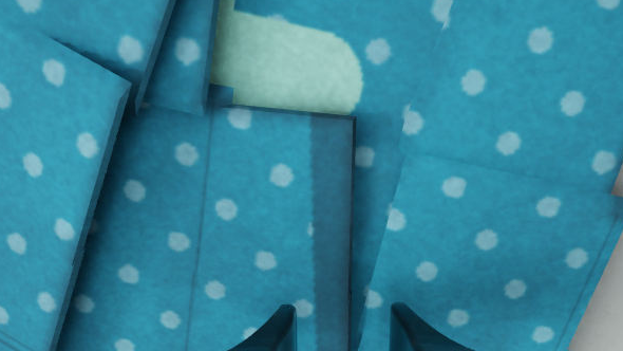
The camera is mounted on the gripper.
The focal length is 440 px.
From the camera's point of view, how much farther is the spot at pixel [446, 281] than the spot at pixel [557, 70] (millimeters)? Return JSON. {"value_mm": 24}
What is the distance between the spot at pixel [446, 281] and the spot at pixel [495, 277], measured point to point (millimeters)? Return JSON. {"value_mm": 19}
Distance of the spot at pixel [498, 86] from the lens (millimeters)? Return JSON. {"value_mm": 151}
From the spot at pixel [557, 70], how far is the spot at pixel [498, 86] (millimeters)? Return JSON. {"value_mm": 20}
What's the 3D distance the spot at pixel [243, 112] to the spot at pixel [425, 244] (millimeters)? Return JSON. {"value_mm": 84}
